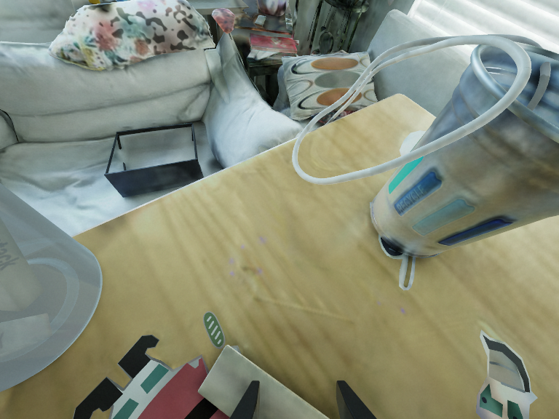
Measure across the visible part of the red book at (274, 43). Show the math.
Actual span ≈ 24.5 cm
Edges: (250, 41), (296, 46)
Span in the image = sqrt((296 - 250)^2 + (46 - 41)^2) = 46 px
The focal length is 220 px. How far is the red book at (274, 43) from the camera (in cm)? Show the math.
Depth = focal length * actual span / span in the image = 220 * 24.5 / 46 = 117.2 cm
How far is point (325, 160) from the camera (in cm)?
22.7
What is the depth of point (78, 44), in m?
0.78
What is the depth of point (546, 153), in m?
0.08
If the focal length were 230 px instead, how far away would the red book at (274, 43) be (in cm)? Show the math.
Depth = focal length * actual span / span in the image = 230 * 24.5 / 46 = 122.5 cm
